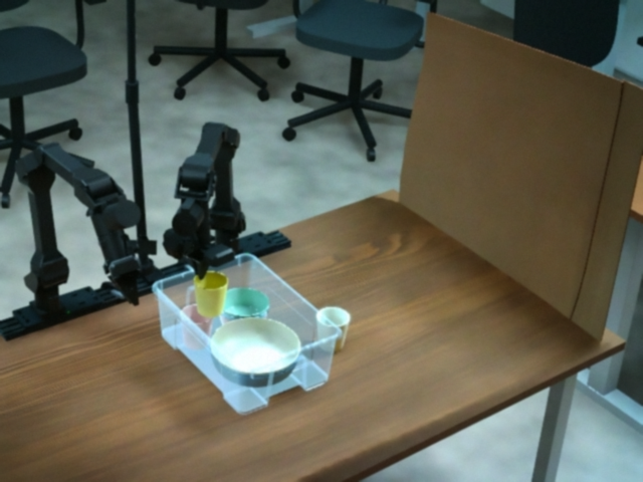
1. Find the true width of the yellow cup near 209,295. Measure in metres. Leave out the unit.
0.07
2. how long the yellow cup near 209,295 in real life
Measure in metres. Leave out the unit.
0.10
